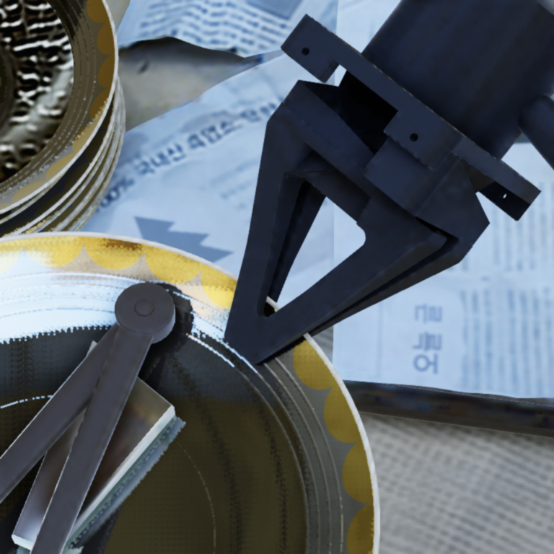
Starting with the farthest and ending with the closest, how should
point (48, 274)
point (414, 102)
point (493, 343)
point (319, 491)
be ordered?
point (493, 343), point (48, 274), point (319, 491), point (414, 102)

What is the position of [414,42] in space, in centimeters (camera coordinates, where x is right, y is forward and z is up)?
(4.2, 52.5, 7.2)

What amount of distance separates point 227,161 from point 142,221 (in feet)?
0.18

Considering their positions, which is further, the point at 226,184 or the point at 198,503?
the point at 226,184

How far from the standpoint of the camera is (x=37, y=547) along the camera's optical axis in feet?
1.71

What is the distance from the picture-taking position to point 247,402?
56.0cm

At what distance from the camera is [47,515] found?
527 mm

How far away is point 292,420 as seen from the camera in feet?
1.81

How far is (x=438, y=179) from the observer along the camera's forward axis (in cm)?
50.0

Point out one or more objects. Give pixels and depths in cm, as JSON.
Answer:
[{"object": "dark metal calipers", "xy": [115, 353], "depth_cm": 55.4}]

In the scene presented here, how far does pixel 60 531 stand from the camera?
20.62 inches

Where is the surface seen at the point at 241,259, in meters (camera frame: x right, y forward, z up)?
(-0.018, 0.856, 0.009)

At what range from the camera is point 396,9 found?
0.54 m

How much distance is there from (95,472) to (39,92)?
373mm

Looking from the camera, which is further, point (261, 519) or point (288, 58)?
point (288, 58)

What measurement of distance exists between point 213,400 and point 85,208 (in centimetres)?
32.0

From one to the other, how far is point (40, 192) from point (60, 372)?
268mm

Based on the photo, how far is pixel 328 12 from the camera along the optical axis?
962mm
